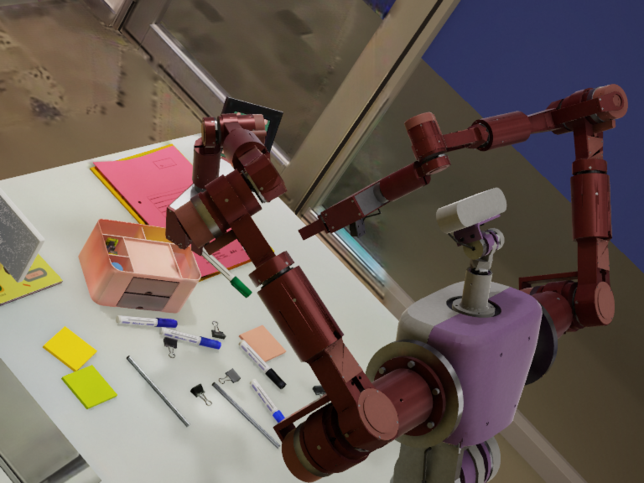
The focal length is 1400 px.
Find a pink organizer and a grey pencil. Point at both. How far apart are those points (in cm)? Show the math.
Pink organizer: pixel (165, 265), depth ≈ 270.8 cm
Grey pencil: pixel (181, 418), depth ≈ 255.0 cm
Gap in the image plane ≈ 27.8 cm
Depth gap = 270.8 - 255.0 = 15.8 cm
Straight-line distance = √(gap in the image plane² + depth gap²) = √(27.8² + 15.8²) = 32.0 cm
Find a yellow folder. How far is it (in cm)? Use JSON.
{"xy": [105, 179], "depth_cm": 294.4}
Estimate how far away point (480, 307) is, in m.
2.301
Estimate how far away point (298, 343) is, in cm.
200.0
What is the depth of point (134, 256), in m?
2.680
